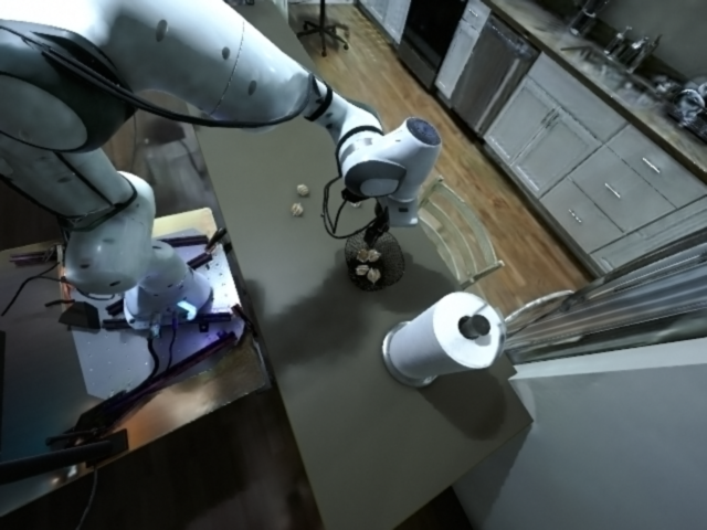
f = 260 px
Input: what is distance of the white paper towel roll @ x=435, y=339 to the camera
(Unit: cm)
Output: ~46.1 centimeters
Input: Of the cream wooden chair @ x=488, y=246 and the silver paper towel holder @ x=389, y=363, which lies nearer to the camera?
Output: the silver paper towel holder
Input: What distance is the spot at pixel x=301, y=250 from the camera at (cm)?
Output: ~83.7 centimeters
